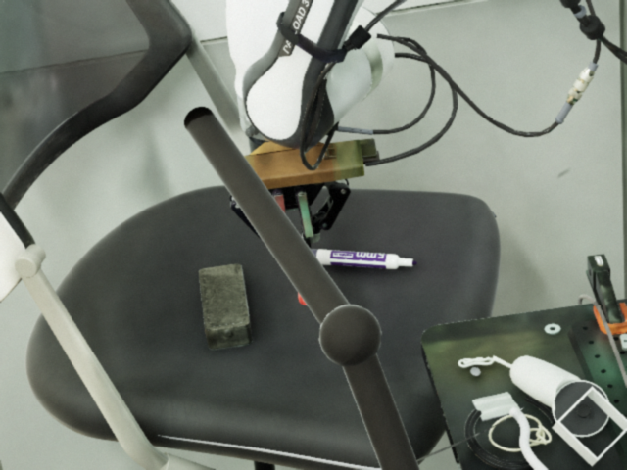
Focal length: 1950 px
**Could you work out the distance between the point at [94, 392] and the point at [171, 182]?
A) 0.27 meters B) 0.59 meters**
B

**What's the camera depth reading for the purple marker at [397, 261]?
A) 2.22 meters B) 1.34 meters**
A

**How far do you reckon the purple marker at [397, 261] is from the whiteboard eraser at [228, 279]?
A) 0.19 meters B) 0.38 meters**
A

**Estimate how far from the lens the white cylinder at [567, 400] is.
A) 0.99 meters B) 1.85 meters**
B

